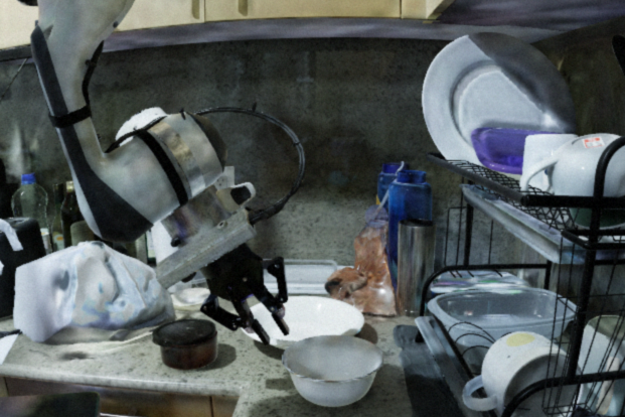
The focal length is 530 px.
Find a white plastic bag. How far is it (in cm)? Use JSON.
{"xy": [55, 295], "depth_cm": 89.1}
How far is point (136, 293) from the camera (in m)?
0.939
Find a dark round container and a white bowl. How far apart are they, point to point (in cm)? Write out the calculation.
Dark round container: pixel (203, 349), depth ≈ 84.0 cm
White bowl: pixel (332, 384), depth ≈ 69.1 cm
Offset across the image ≈ 19.9 cm
Depth offset = 84.0 - 69.1 = 14.9 cm
Distance = √(offset across the image² + depth offset²) = √(19.9² + 14.9²) = 24.9 cm
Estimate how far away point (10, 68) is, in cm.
129.2
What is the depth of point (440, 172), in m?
1.277
